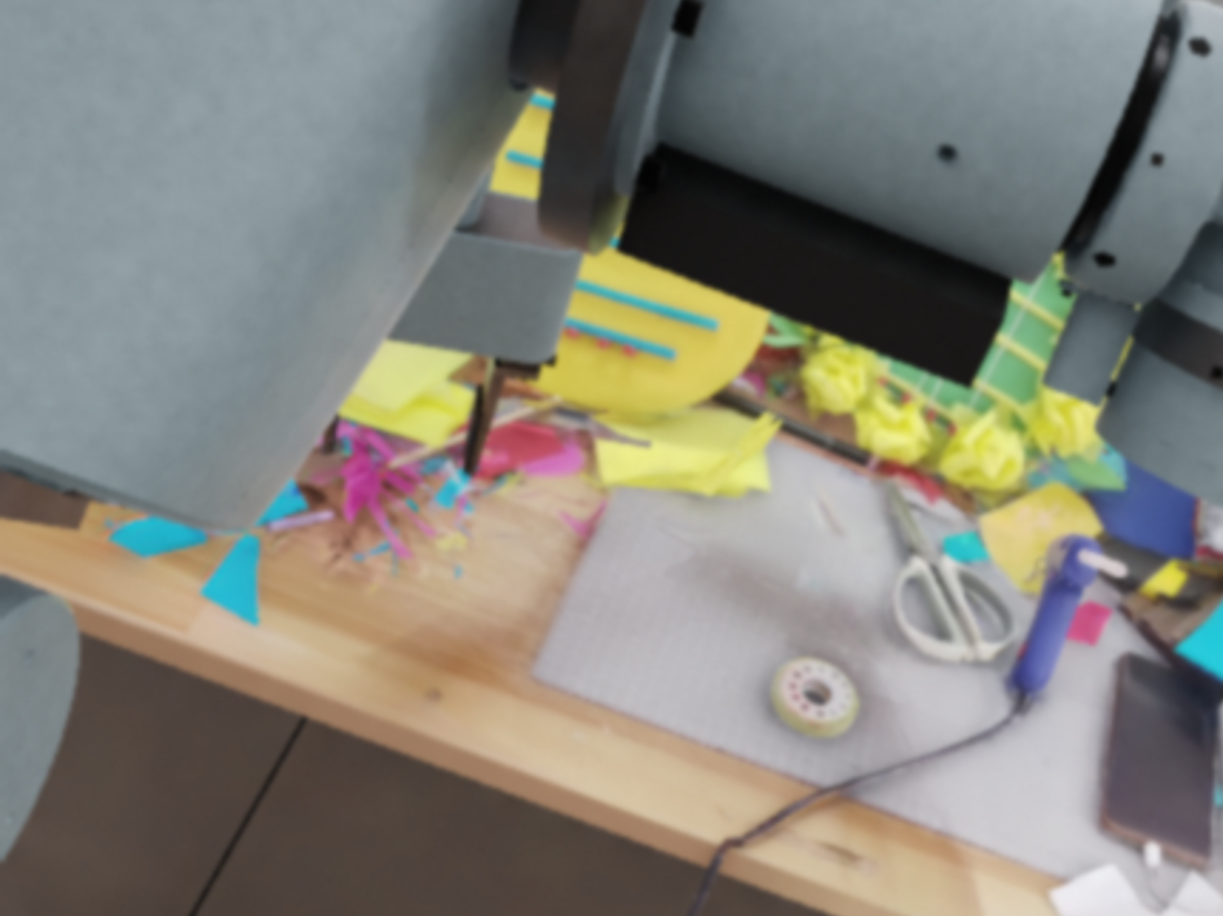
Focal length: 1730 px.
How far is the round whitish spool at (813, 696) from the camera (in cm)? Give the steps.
Real size ≈ 5.5 cm
Opposite edges: (774, 677), (852, 716)
Size in pixels = √((852 − 774)² + (716 − 677)²) = 87 px
Depth = focal length × real size ÷ size in pixels = 1730 × 5.5 ÷ 87 = 109.4 cm
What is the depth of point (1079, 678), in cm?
117.4
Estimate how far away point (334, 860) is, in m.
1.78
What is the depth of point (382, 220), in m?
0.45
